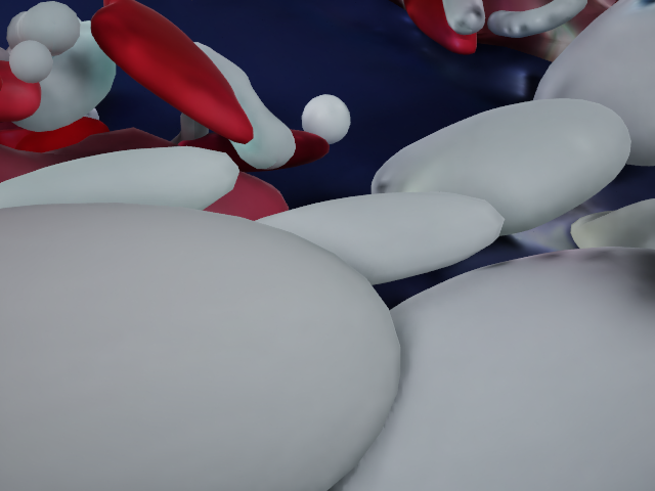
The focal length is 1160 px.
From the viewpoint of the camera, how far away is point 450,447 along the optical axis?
23.2 cm

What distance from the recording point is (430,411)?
0.772 ft

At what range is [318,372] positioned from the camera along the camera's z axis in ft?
0.741

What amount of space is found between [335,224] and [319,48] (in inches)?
8.52

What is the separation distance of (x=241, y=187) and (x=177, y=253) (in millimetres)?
82

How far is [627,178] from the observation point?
412 millimetres

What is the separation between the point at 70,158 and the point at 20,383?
0.102 meters

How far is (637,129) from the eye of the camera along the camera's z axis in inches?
14.43

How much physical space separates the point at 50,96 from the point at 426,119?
6.32 inches

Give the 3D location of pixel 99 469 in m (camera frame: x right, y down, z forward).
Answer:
(-0.042, 0.041, 0.213)

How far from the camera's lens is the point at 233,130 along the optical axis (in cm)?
30.2

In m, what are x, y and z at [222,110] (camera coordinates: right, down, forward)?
(-0.027, -0.035, 0.301)

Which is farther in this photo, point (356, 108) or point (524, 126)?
point (356, 108)

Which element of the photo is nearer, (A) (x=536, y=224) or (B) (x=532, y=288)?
(B) (x=532, y=288)

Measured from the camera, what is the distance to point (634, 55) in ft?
1.209

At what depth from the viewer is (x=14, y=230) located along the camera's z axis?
23.0cm

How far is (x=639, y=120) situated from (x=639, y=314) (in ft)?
0.432

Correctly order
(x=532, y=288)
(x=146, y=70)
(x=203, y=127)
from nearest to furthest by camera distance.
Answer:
1. (x=532, y=288)
2. (x=146, y=70)
3. (x=203, y=127)

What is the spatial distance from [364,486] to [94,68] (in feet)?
0.476

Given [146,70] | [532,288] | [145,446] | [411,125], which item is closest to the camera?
[145,446]

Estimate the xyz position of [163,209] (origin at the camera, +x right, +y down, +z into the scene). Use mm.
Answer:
(-34, -8, 243)

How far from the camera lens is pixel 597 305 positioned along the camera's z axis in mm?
250

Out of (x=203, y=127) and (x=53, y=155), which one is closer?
(x=53, y=155)
